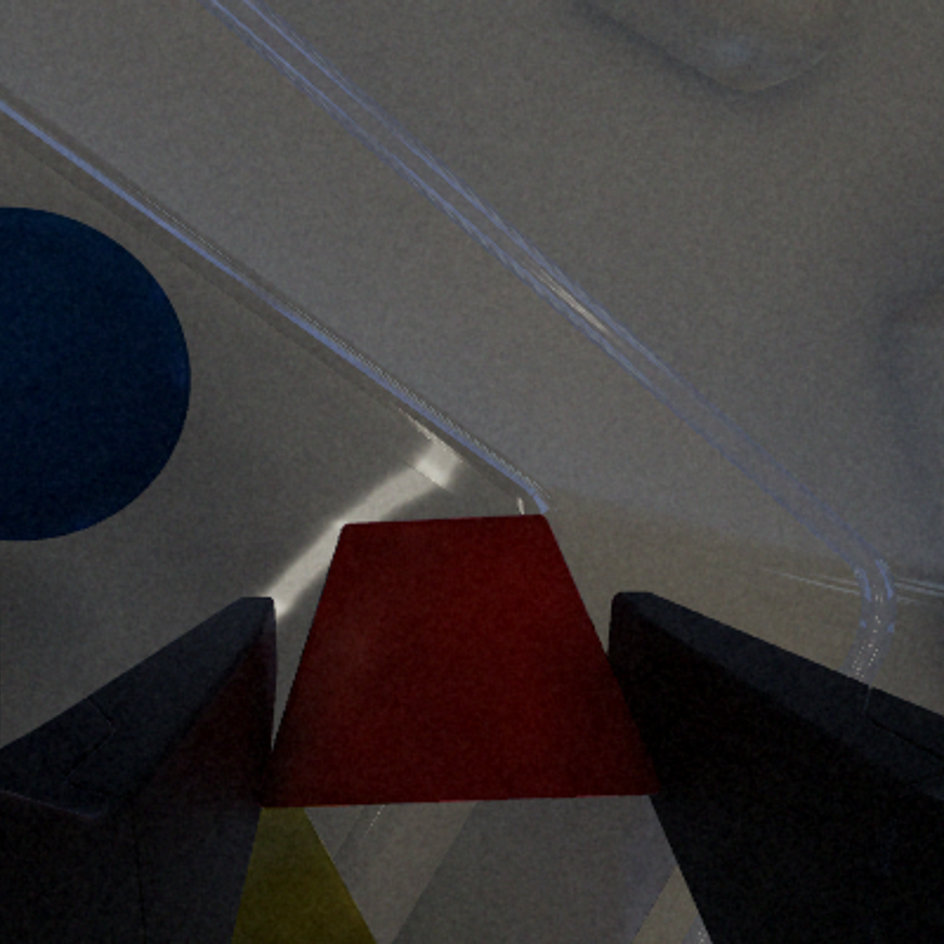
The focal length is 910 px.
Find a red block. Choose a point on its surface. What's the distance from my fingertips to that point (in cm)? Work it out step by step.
Where the fingertips would meet: at (426, 636), depth ≈ 11.2 cm
Red block: at (430, 709), depth ≈ 9.6 cm
Forward = object depth − fingertip depth = 9.6 − 11.2 = -1.6 cm
Right of the fingertips ≈ -0.1 cm
Down from the fingertips ≈ 0.5 cm
Straight-line distance = √(forward² + right² + down²) = √((-1.6)² + (-0.1)² + 0.5²) = 1.7 cm
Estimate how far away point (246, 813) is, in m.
0.091
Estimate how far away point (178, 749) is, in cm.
6.9
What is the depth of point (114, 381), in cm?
8.1
